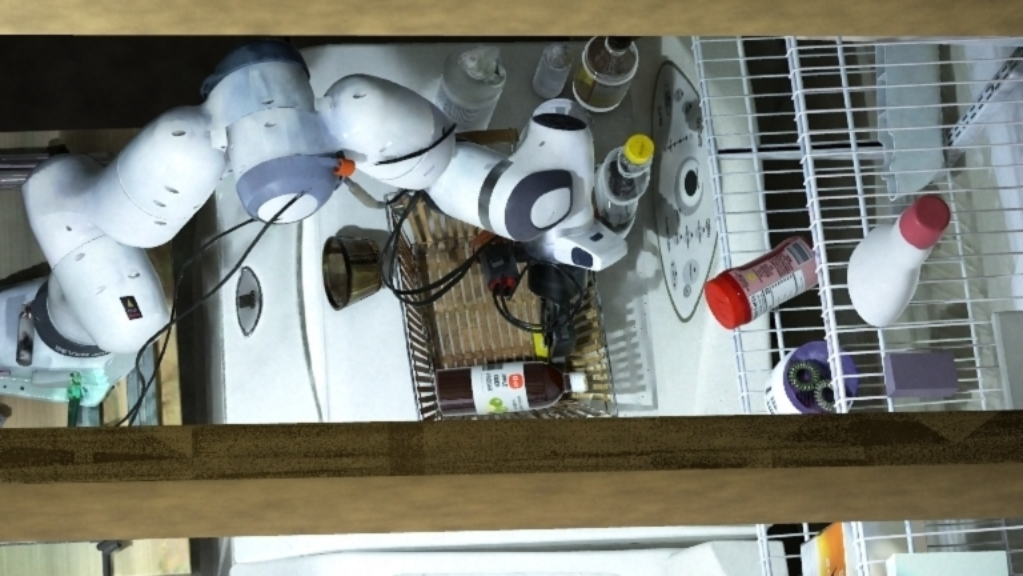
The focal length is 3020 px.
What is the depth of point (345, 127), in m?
3.387
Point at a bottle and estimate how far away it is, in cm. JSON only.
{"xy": [616, 71], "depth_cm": 389.8}
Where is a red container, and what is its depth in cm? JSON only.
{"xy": [770, 286], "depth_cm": 357.8}
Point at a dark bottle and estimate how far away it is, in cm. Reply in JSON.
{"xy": [506, 396], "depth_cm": 380.9}
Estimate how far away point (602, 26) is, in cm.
241.2
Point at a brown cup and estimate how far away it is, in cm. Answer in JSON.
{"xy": [341, 274], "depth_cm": 389.9}
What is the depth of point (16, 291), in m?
3.845
